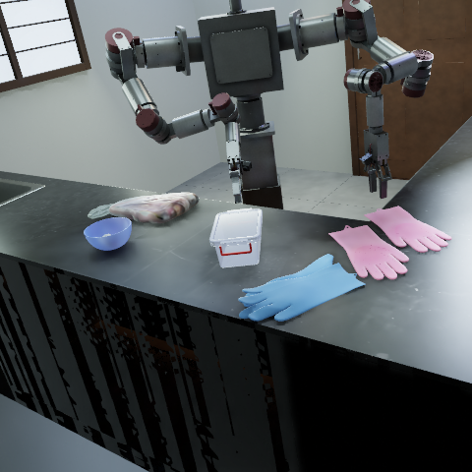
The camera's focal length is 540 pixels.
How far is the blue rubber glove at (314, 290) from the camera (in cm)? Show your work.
Real size: about 31.3 cm
Edges: (241, 311), (356, 279)
Size in pixels = sqrt((356 - 241)^2 + (311 - 279)^2) = 119 px
Distance from the camera = focal length * real size / size in pixels = 540 * 31.3 / 119 = 142.0 cm
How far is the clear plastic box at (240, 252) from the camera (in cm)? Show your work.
Real size: about 12.3 cm
Edges: (217, 256), (260, 250)
Size in pixels = sqrt((260 - 217)^2 + (256 - 250)^2) = 43 px
Distance from the camera = focal length * real size / size in pixels = 540 * 12.3 / 43 = 154.5 cm
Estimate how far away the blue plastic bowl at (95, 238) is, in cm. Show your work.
Real size: about 13.9 cm
Edges: (88, 241), (131, 226)
Size in pixels = sqrt((131 - 88)^2 + (241 - 226)^2) = 46 px
Distance from the camera = focal length * real size / size in pixels = 540 * 13.9 / 46 = 163.2 cm
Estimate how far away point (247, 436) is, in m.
1.510
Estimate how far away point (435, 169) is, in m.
2.032
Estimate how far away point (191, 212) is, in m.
1.952
